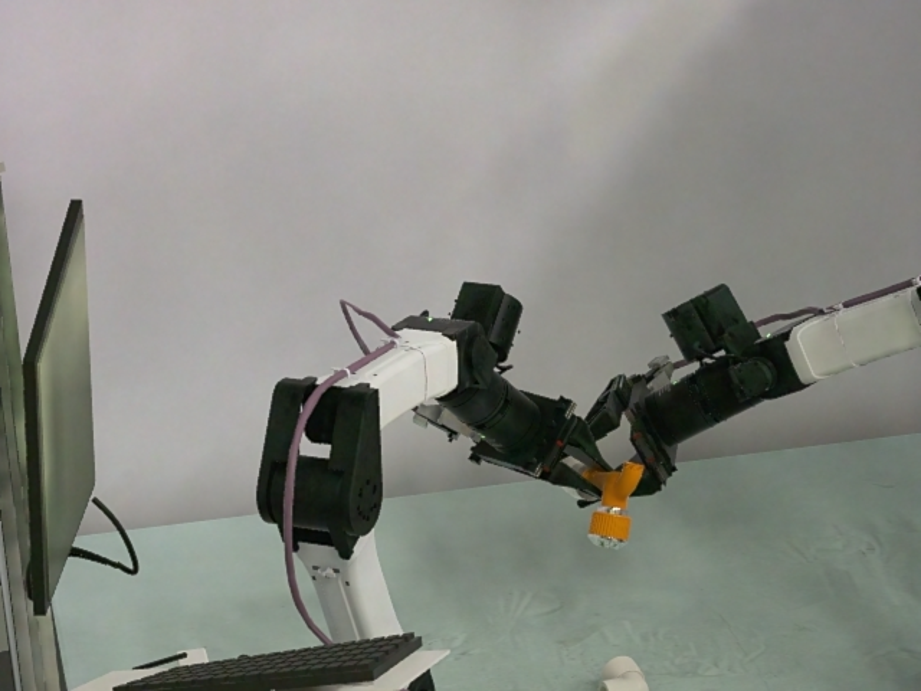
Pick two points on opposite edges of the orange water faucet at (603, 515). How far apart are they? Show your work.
Physical size: about 7.1 cm
Edges: (597, 545), (612, 472)
Apparent size = sqrt((612 - 597)^2 + (545 - 472)^2) = 75 px
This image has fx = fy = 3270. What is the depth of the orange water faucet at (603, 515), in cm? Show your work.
Depth = focal length * physical size / apparent size = 3270 * 7.1 / 75 = 309.6 cm
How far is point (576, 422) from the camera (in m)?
3.106
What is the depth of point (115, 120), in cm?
356.5
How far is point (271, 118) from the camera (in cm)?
359.5
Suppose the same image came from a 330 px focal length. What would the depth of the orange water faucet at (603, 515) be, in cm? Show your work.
Depth = focal length * physical size / apparent size = 330 * 7.1 / 75 = 31.2 cm
